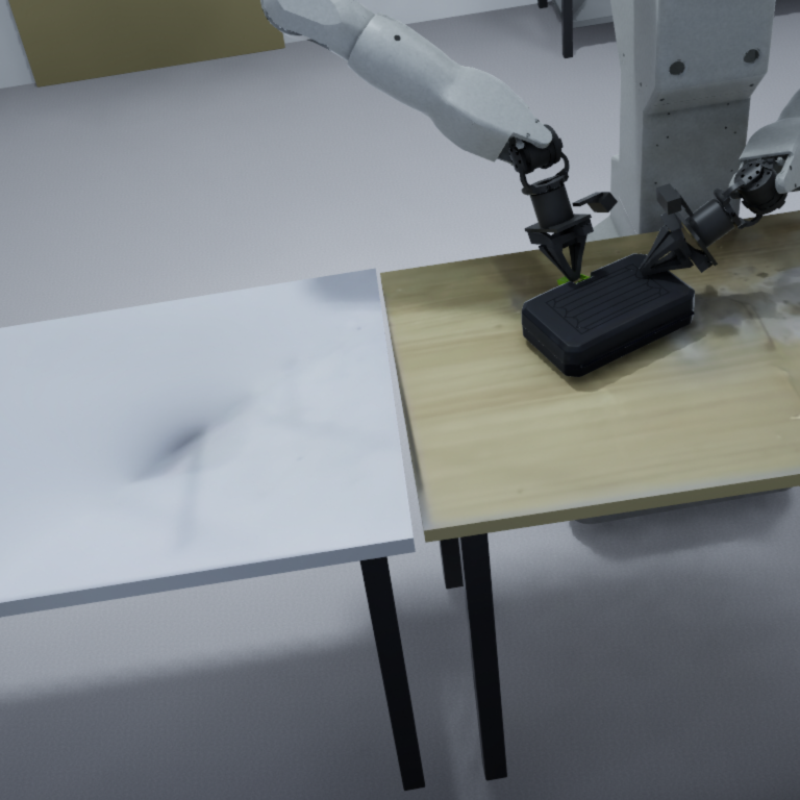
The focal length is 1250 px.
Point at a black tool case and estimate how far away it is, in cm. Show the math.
Pixel: (568, 332)
Endpoints: (533, 345), (676, 276)
Span in the image = sqrt((676 - 533)^2 + (345 - 276)^2) = 159 px
Physical span ≈ 25.4 cm
Depth = focal length * physical span / span in the image = 1250 * 25.4 / 159 = 199.7 cm
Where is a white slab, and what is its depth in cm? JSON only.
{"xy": [171, 405], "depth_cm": 196.1}
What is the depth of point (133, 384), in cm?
200.6
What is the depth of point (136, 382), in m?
2.009
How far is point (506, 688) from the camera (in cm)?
240.7
